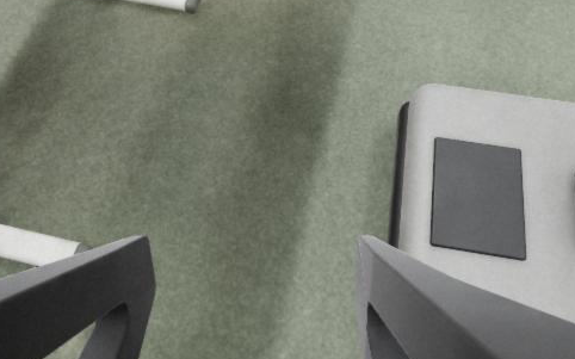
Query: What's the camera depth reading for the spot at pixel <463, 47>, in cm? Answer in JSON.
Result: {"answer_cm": 107.8}
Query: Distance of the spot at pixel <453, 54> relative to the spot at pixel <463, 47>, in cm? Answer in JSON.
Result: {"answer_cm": 3.6}
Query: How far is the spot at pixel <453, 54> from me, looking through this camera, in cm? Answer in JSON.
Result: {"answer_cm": 106.9}
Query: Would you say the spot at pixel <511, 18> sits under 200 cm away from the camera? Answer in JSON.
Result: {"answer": true}
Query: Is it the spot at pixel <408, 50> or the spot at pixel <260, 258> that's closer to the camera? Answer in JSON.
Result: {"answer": "spot at pixel <260, 258>"}
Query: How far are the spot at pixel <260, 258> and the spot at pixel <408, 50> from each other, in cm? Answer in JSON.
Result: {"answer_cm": 64.5}
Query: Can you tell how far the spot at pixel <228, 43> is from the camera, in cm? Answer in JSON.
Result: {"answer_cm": 108.8}
